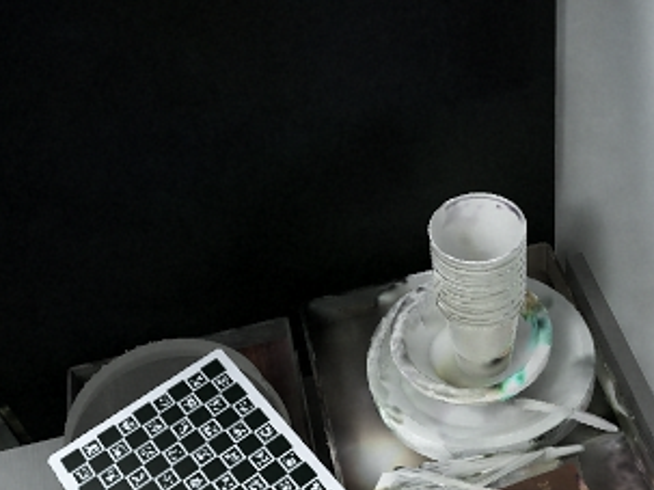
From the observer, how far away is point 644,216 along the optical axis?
796 millimetres

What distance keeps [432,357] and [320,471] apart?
0.570ft

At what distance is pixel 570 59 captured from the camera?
2.938 feet

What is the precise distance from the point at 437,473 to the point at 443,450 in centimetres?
4.7

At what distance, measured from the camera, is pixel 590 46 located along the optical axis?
2.731 feet

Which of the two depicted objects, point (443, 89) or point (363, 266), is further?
point (363, 266)

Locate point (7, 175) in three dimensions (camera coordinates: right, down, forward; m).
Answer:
(-0.295, -0.064, 0.891)

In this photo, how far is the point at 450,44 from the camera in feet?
2.87

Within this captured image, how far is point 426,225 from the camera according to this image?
1.04 metres

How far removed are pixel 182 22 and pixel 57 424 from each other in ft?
1.90

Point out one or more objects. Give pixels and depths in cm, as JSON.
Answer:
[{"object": "white plastic fork", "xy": [456, 486], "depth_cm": 83.6}]

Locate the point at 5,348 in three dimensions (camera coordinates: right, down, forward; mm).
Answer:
(-353, 114, 1056)

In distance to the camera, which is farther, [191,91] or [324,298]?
[324,298]

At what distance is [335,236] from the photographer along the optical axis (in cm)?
102.3

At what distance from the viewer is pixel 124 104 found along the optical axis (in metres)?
0.86

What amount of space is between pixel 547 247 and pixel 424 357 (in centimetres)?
20.0

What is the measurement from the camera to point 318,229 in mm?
1012

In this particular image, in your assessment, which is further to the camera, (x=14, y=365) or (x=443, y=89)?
(x=14, y=365)
